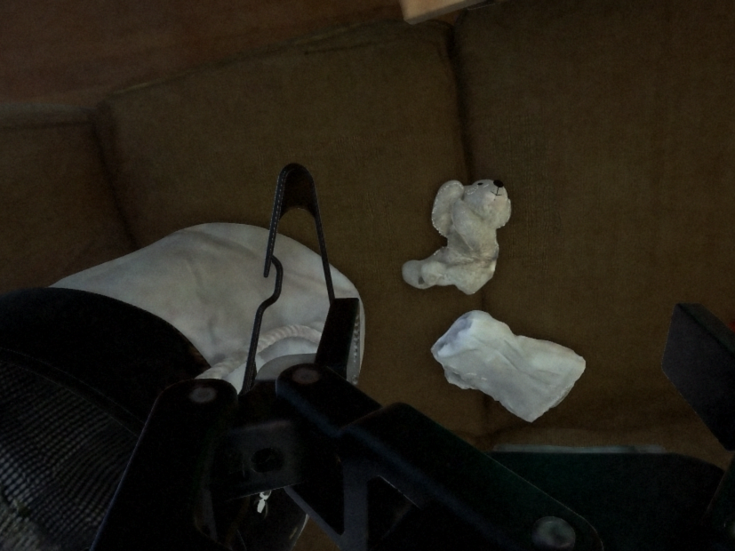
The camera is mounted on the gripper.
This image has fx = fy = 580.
- Suppose you drive the end effector forward by 7 inches. Would you still come up short of the black hanger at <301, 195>?
- Yes
- Figure out whether the black hanger lies left or right of the hand. Answer in a sentence.
- The side of the gripper that the black hanger is on is the left.
- Is the point at <83, 342> found on the right side of the jaws from the camera's view?
- No
- Along the gripper's axis, how far is the point at <83, 342> ahead of the jaws? Answer in a sentence.
- The axial distance from the jaws to the point at <83, 342> is 10.6 inches.
- With depth held fixed, what translation aligns the gripper with the point at <83, 362>? Answer in a sentence.
- The lateral and vertical move bringing the gripper in line with the point at <83, 362> is 11.1 inches left and 6.3 inches down.
- Camera distance of the point at <83, 362>? Answer in a sentence.
- Measured from the camera, the point at <83, 362> is 18.1 inches away.
